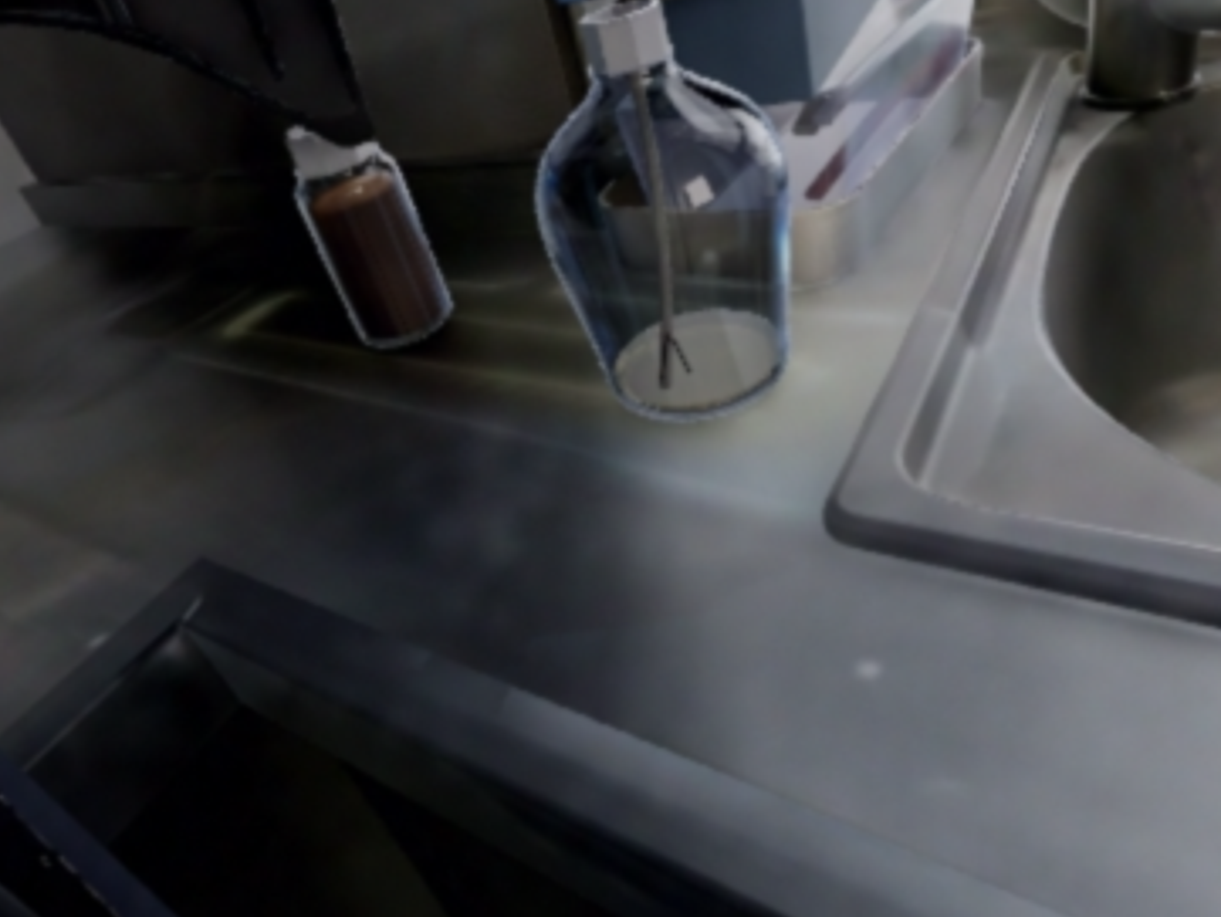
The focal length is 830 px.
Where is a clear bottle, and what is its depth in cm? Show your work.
Position in the image: (627, 170)
Endpoints: (635, 0), (695, 418)
Size in pixels = √((695 - 635)² + (418 - 0)²) = 422 px
Physical size ≈ 11.2 cm
Distance = focal length · physical size / size in pixels = 830 · 11.2 / 422 = 22.0 cm
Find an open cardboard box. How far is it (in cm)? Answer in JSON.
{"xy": [769, 28], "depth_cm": 25.2}
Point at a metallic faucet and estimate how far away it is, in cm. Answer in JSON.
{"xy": [1148, 11], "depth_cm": 33.5}
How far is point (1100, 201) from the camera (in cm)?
35.5
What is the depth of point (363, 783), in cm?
34.9
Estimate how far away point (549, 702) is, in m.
0.179
